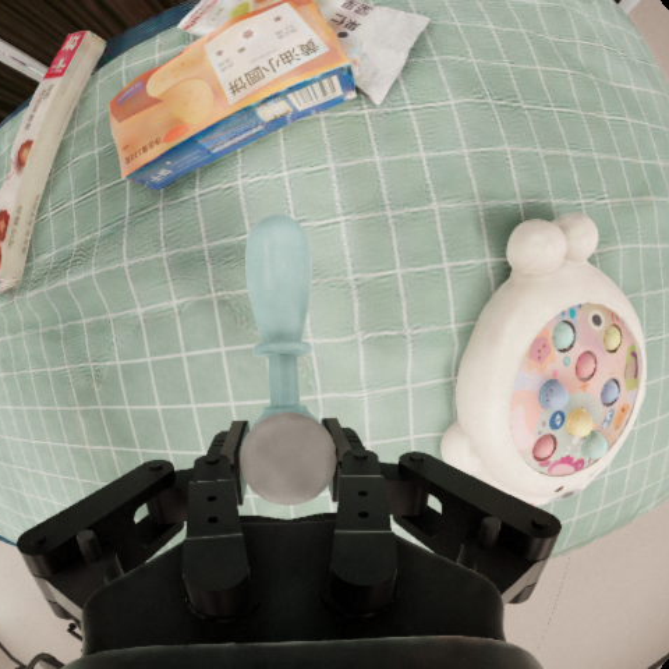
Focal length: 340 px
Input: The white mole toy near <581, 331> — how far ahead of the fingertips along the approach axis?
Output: About 1.8 inches.
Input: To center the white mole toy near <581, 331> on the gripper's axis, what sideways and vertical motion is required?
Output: 8.7 inches right, 1.8 inches up.
